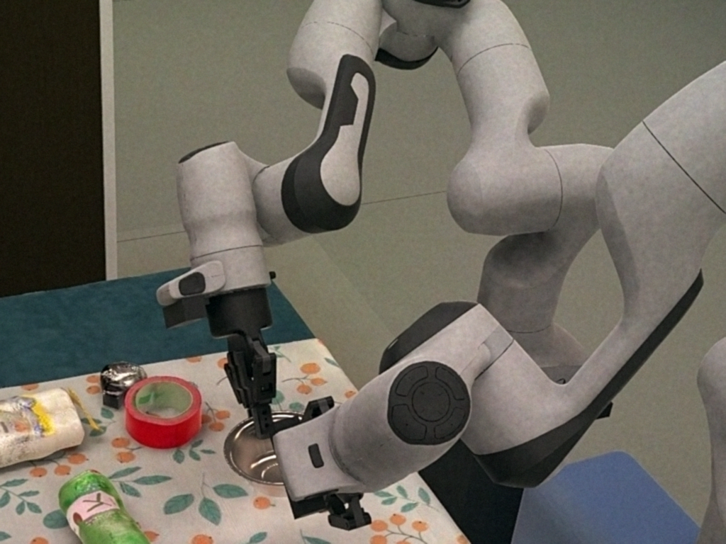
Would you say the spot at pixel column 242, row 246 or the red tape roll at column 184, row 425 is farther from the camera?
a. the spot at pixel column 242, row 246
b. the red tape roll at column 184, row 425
b

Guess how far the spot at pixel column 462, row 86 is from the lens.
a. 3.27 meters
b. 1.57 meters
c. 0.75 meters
b

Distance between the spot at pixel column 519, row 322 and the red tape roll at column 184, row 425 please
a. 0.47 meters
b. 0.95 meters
a

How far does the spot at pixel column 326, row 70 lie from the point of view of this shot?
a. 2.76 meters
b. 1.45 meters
b

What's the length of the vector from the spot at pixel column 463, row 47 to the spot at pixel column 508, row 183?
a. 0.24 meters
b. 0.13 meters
a

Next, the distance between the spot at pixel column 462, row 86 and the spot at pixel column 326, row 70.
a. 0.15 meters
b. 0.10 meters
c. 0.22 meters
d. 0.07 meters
c

